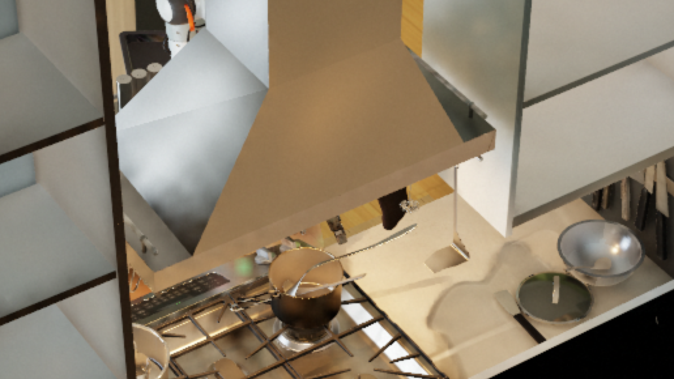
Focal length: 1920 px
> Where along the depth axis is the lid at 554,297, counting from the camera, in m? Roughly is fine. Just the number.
4.5
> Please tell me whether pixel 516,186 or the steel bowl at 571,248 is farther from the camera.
steel bowl at 571,248
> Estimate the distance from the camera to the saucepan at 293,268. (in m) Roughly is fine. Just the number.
4.5
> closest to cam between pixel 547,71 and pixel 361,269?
pixel 547,71
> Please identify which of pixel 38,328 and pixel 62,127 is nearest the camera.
pixel 62,127
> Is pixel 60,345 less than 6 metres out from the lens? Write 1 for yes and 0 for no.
1
